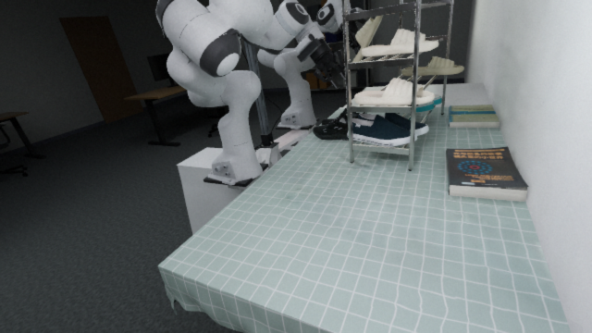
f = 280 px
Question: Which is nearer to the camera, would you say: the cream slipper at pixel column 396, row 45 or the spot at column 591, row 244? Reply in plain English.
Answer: The spot at column 591, row 244 is in front.

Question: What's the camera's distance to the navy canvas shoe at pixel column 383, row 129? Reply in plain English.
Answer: Somewhere near 1.007 m.

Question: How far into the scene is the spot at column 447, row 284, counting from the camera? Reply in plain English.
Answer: Its depth is about 0.557 m.

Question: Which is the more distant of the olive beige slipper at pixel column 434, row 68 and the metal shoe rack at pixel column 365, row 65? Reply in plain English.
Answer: The olive beige slipper lies farther out.

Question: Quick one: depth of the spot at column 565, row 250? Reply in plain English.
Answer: It's 0.492 m away.

